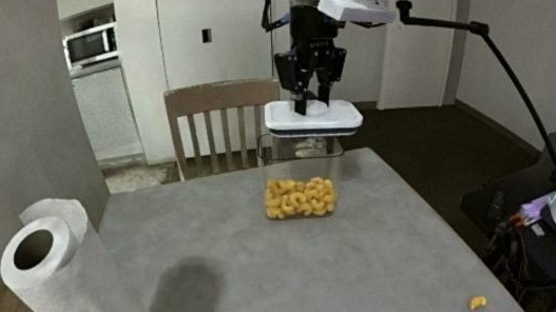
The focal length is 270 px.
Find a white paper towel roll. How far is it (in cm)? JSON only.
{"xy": [73, 270], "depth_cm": 12.8}
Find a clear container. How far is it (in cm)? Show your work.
Pixel: (315, 162)
Endpoints: (260, 177), (340, 177)
Apparent span = 340 − 260 = 80 px
True span ≈ 14.8 cm
Distance from the camera = focal length × true span / apparent span = 270 × 14.8 / 80 = 50.0 cm
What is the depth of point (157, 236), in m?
0.50
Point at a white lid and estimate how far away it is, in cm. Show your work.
Pixel: (338, 112)
Endpoints: (264, 119), (361, 116)
Apparent span = √((361 − 264)² + (119 − 116)²) = 97 px
True span ≈ 15.8 cm
Distance from the camera = focal length × true span / apparent span = 270 × 15.8 / 97 = 44.0 cm
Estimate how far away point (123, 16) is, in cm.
147.1
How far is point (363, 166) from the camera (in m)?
0.71
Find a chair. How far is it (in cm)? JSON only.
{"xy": [206, 93], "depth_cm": 93.0}
